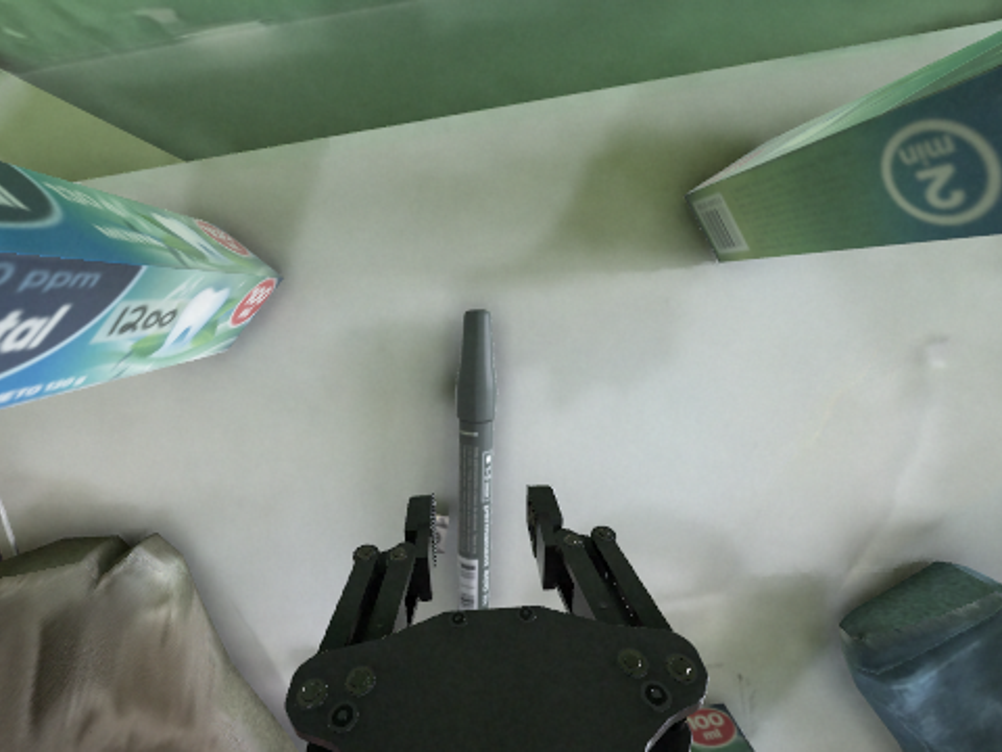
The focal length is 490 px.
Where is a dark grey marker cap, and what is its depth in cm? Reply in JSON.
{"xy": [483, 379], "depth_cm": 19.3}
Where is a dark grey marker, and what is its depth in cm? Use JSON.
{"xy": [470, 481], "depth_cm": 20.1}
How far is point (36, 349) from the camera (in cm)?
9.7
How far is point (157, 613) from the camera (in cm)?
19.9
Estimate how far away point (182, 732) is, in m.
0.192
